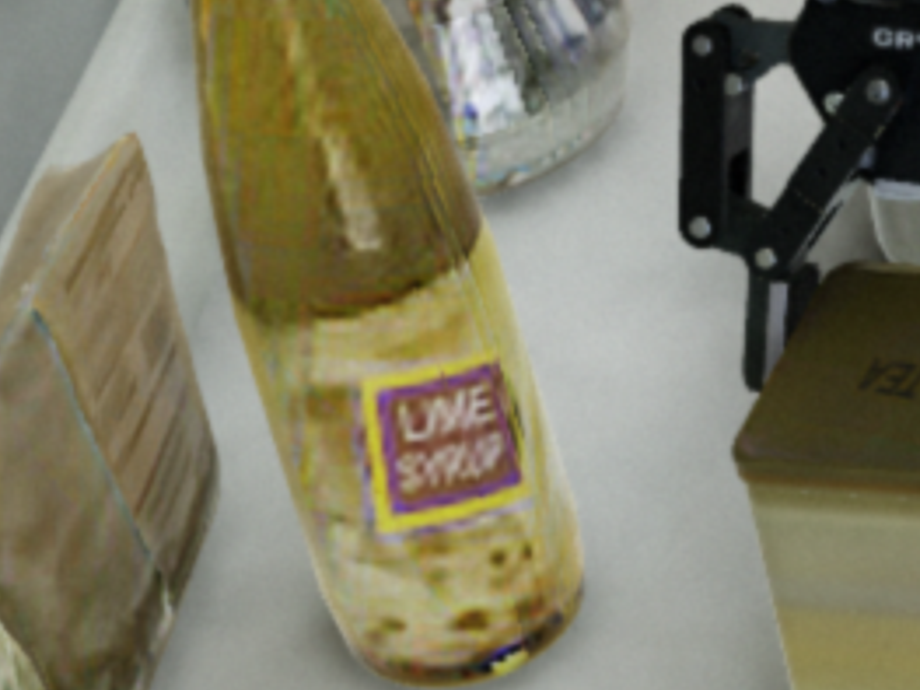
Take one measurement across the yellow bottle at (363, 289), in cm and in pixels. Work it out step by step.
Physical size ≈ 7.4 cm
Opposite edges: (238, 328), (496, 249)
Apparent size = sqrt((496 - 238)^2 + (328 - 249)^2) = 270 px
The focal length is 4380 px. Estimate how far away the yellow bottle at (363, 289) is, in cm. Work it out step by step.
Depth = focal length * physical size / apparent size = 4380 * 7.4 / 270 = 120.0 cm
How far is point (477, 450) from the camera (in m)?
1.205
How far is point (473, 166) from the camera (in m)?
1.437
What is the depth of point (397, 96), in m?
1.160
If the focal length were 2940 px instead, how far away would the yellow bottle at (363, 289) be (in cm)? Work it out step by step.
Depth = focal length * physical size / apparent size = 2940 * 7.4 / 270 = 80.6 cm
